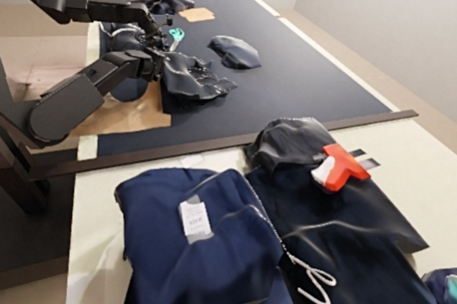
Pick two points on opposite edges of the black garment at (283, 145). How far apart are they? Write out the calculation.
True size ≈ 26.4 cm
Edge pixels: (245, 155), (330, 133)
Apparent size = √((330 − 245)² + (155 − 133)²) = 88 px
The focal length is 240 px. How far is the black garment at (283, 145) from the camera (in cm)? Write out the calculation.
Distance from the camera = focal length × true size ÷ apparent size = 240 × 26.4 ÷ 88 = 72.0 cm
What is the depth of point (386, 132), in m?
0.896
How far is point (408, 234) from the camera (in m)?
0.534
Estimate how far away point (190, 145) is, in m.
0.720
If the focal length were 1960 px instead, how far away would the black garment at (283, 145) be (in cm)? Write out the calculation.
Distance from the camera = focal length × true size ÷ apparent size = 1960 × 26.4 ÷ 88 = 588.0 cm
